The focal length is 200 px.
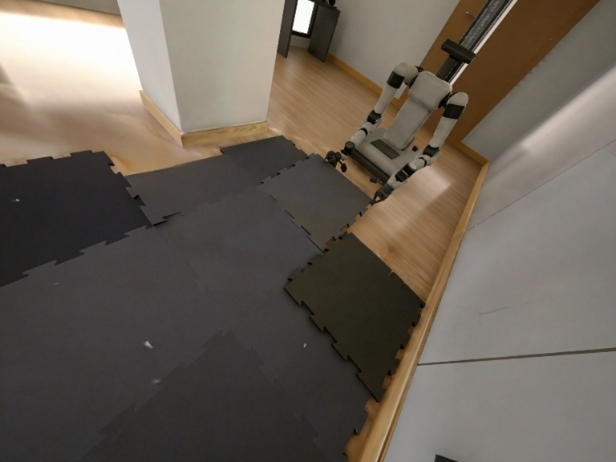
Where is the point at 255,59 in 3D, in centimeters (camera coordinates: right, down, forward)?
(-26.5, -86.3, 99.8)

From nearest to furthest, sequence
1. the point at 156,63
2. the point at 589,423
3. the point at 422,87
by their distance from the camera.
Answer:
the point at 589,423
the point at 156,63
the point at 422,87

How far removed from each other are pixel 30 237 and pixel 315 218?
97.5 cm

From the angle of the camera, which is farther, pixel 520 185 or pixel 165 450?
pixel 520 185

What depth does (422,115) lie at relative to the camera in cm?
122.5

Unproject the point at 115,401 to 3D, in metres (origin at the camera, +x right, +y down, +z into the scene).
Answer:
(-0.459, 0.405, 0.471)

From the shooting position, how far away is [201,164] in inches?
39.24

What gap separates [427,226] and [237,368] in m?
1.358

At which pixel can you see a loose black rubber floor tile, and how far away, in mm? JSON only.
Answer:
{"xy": [358, 315], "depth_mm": 778}

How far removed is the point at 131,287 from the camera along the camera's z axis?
60.9cm

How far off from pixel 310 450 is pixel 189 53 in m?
1.417

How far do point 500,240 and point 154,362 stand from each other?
1372mm

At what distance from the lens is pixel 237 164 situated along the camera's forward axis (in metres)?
1.078

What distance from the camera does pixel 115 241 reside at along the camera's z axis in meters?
0.669

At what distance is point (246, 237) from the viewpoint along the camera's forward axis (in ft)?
2.754

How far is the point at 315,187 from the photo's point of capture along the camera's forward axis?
1115mm

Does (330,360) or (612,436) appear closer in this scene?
(612,436)

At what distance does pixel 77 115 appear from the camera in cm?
94.3
